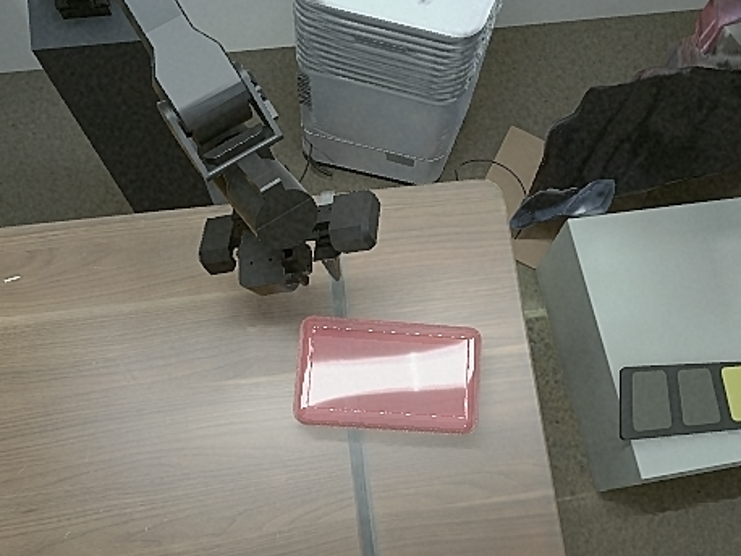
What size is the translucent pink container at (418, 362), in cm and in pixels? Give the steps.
Real size ≈ 20.3 cm
Edge pixels: (296, 369), (480, 382)
Apparent size = √((480 − 296)² + (382 − 369)²) = 184 px
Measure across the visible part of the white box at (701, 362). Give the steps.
Real size ≈ 52.2 cm
Edge pixels: (667, 207), (724, 468)
Apparent size = √((724 − 667)² + (468 − 207)²) = 267 px
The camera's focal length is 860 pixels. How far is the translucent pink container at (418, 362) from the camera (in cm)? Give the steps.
Depth = focal length × real size ÷ apparent size = 860 × 20.3 ÷ 184 = 94.9 cm
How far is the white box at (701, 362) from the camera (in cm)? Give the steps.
Depth = focal length × real size ÷ apparent size = 860 × 52.2 ÷ 267 = 168.1 cm
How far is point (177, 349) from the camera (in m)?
0.992
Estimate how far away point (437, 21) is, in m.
1.431
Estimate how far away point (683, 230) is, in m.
1.702
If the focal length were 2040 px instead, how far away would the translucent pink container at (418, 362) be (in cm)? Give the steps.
Depth = focal length × real size ÷ apparent size = 2040 × 20.3 ÷ 184 = 225.1 cm
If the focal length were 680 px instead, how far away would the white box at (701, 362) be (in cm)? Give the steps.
Depth = focal length × real size ÷ apparent size = 680 × 52.2 ÷ 267 = 132.9 cm
